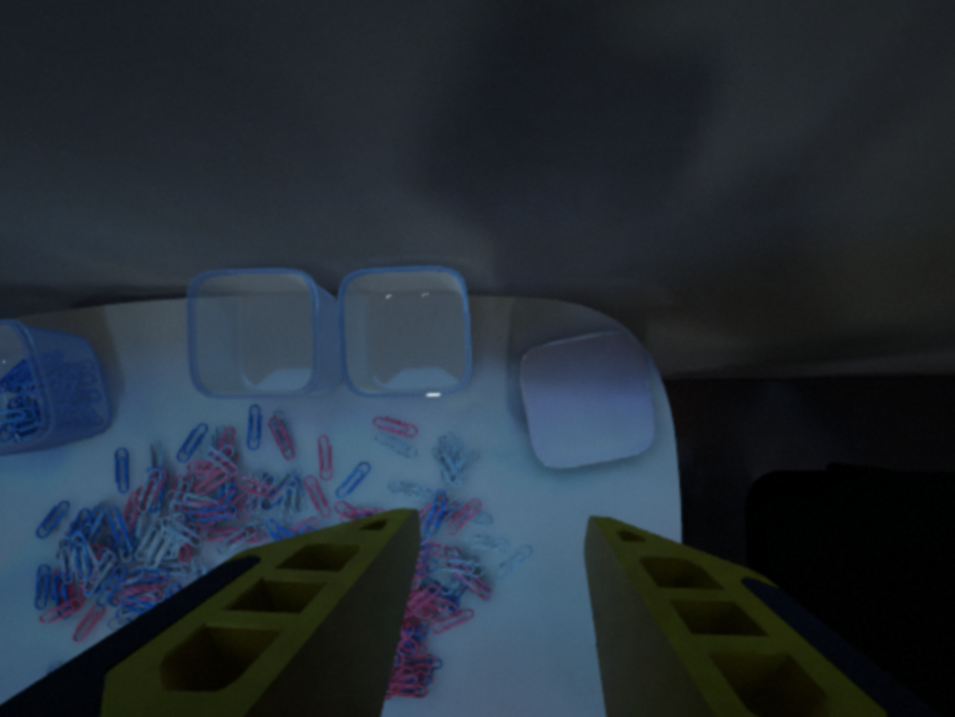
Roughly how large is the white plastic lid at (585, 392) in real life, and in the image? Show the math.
True size ≈ 8.0 cm
Edges: (576, 338), (598, 462)
Size in the image = √((598 − 576)² + (462 − 338)²) = 126 px
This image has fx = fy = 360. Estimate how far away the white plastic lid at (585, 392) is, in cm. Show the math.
Depth = focal length × true size ÷ size in the image = 360 × 8.0 ÷ 126 = 22.9 cm
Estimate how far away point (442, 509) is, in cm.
24.4
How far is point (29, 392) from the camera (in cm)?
23.6
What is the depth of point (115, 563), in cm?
24.5
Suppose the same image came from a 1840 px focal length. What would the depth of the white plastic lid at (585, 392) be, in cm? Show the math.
Depth = focal length × true size ÷ size in the image = 1840 × 8.0 ÷ 126 = 116.8 cm
